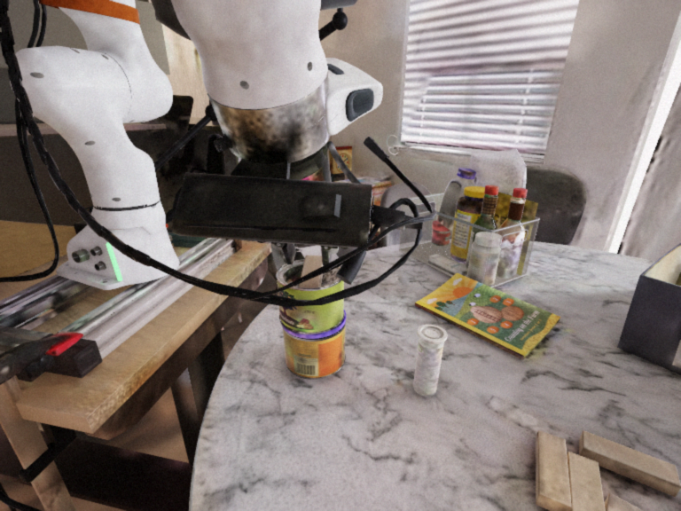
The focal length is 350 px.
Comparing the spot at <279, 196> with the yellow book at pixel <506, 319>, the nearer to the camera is the spot at <279, 196>.
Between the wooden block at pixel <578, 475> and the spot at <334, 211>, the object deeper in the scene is the wooden block at pixel <578, 475>.
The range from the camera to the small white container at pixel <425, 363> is 415 mm.
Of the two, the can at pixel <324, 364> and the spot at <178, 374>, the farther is the spot at <178, 374>.
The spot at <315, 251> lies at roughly 1563 mm from the camera.
